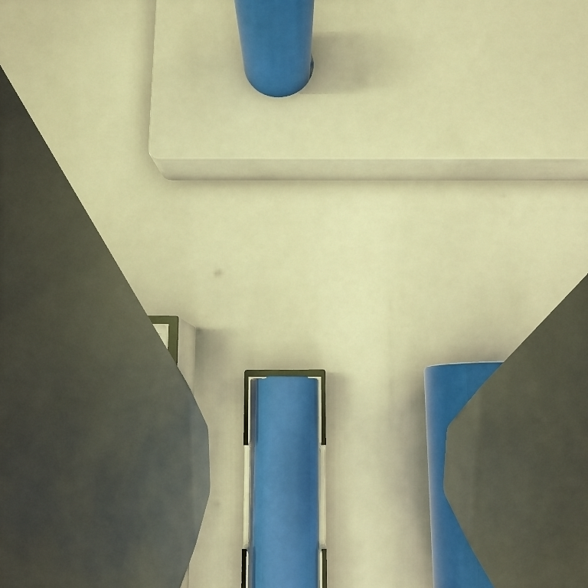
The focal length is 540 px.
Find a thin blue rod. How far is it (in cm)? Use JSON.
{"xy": [280, 555], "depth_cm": 11.2}
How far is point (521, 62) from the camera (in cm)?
13.3
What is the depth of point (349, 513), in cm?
12.7
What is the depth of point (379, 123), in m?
0.130
